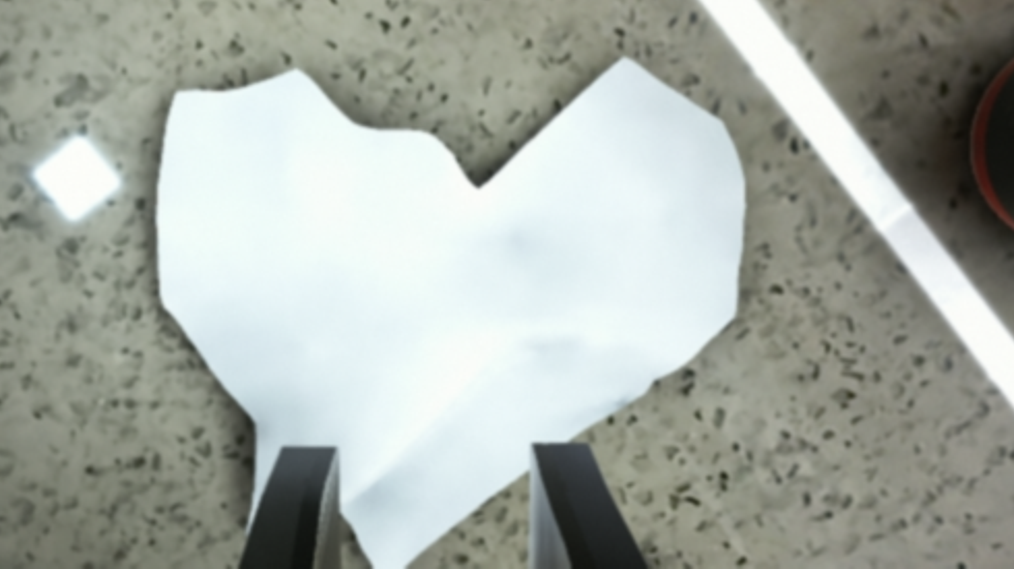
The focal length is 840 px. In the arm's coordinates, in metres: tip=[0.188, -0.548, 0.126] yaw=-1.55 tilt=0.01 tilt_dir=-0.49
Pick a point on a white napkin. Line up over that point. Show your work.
White napkin: pixel (427, 278)
Where the gripper would land: (424, 360)
Error right in the image ≈ 0.000 m
Error up in the image ≈ 0.016 m
Image right, in the arm's axes = (cos(yaw), sin(yaw)) = (cos(-1.55), sin(-1.55)) = (0.021, -1.000)
Image up, in the arm's axes = (-sin(yaw), cos(yaw)) = (1.000, 0.021)
Move = error right × image right + error up × image up = 0.000 × (0.021, -1.000) + 0.016 × (1.000, 0.021) = (0.016, 0.000) m
Goal = tip + move = (0.188, -0.548) + (0.016, 0.000) = (0.204, -0.548) m
Distance to move = √(0.016² + 0.000²) = 0.016 m
Already lined up (within 0.02 m)? 0.016 < 0.02, so yes
